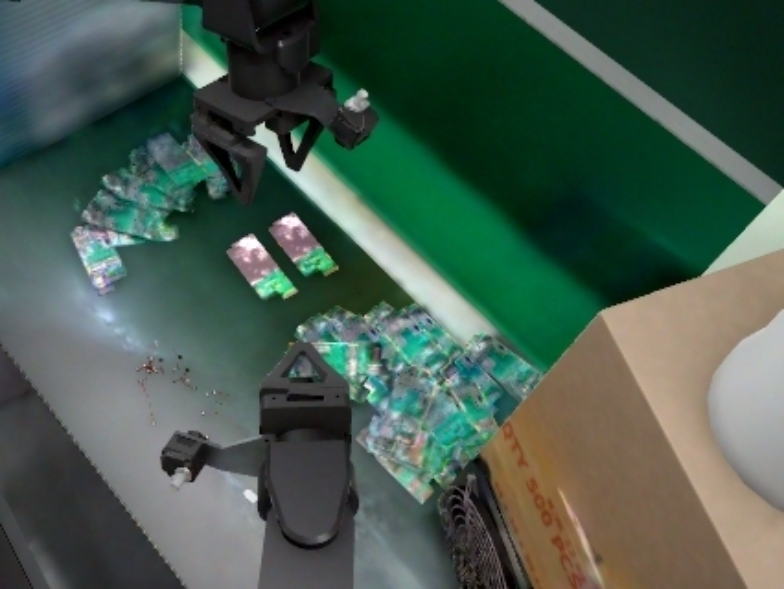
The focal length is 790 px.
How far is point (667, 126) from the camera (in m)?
1.057
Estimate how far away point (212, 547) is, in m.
0.739
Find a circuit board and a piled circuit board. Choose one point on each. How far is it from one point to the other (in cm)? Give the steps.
Circuit board: pixel (92, 249), depth ≈ 88.2 cm
Piled circuit board: pixel (457, 424), depth ≈ 80.3 cm
Gap across the image ≈ 43.5 cm
Depth gap = 88.2 − 80.3 = 7.9 cm
Straight-line distance = √(gap across the image² + depth gap²) = √(43.5² + 7.9²) = 44.2 cm
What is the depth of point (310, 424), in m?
0.564
